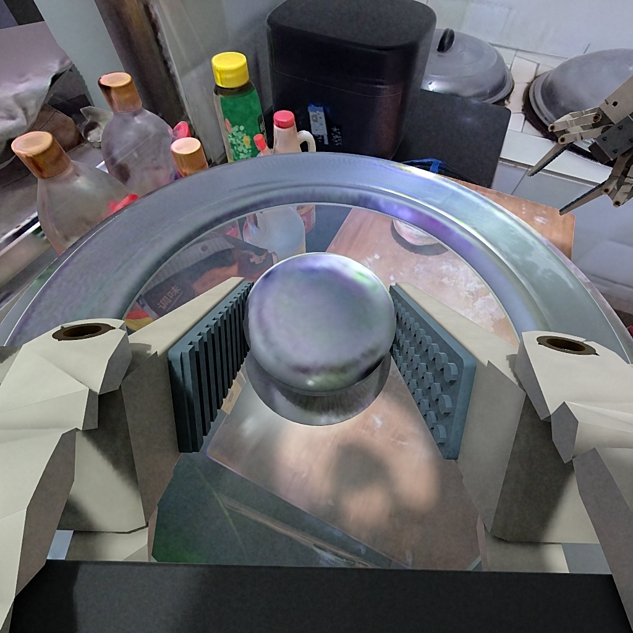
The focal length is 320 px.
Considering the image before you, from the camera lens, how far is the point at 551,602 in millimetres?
17

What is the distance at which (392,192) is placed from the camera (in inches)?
6.33

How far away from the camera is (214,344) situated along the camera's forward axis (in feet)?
0.206

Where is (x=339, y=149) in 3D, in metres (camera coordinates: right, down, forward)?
(0.047, -0.351, 0.678)

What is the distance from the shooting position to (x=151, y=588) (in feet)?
0.057

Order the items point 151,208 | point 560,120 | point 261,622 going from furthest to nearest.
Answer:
1. point 560,120
2. point 151,208
3. point 261,622

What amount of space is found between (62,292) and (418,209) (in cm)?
16.1

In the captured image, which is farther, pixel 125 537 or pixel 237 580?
pixel 125 537

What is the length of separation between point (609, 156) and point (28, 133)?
0.541m

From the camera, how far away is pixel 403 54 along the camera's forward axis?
1.737ft

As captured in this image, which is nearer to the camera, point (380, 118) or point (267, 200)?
point (267, 200)

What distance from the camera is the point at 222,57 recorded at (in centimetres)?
47.8

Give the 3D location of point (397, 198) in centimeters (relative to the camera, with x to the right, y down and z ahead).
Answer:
(3.9, -5.6, 15.3)

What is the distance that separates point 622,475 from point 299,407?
0.086m

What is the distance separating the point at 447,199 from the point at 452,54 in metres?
1.200

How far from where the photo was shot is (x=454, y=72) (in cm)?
98.6

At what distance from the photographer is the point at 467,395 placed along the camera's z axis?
0.051m

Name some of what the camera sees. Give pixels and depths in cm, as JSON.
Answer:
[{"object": "clear bottle", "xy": [283, 140], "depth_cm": 44.2}]
